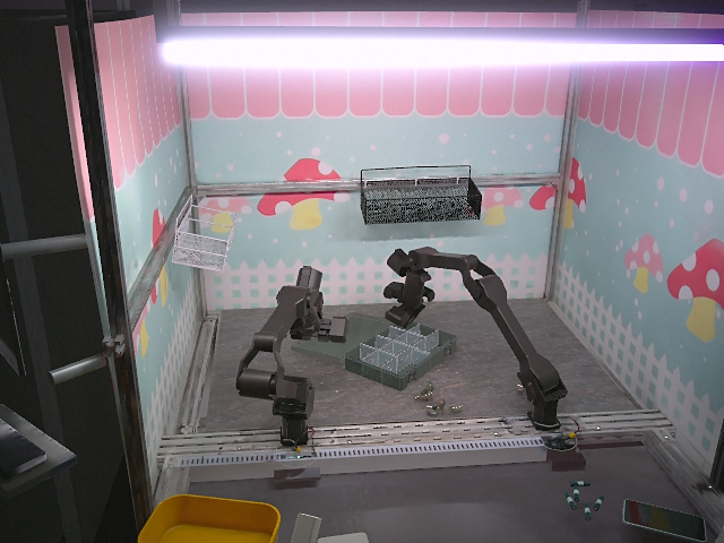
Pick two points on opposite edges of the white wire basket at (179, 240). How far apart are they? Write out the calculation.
Physical size ≈ 15.5 cm
Edge pixels: (175, 227), (232, 238)
Apparent size = √((232 - 175)² + (238 - 227)²) = 58 px
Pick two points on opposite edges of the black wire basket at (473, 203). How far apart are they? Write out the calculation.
Physical size ≈ 37.9 cm
Edge pixels: (361, 196), (479, 191)
Apparent size = √((479 - 361)² + (196 - 191)²) = 118 px
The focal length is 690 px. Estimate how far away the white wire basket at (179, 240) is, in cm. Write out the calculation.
Depth = focal length × physical size / apparent size = 690 × 15.5 / 58 = 184.4 cm
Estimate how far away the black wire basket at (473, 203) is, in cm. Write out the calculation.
Depth = focal length × physical size / apparent size = 690 × 37.9 / 118 = 221.6 cm
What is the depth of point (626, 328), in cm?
191.0
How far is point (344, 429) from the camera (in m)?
1.680
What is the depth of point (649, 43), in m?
1.128
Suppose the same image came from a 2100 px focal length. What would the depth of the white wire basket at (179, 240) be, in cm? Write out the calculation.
Depth = focal length × physical size / apparent size = 2100 × 15.5 / 58 = 561.2 cm
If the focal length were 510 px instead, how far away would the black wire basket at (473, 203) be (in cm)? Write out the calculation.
Depth = focal length × physical size / apparent size = 510 × 37.9 / 118 = 163.8 cm
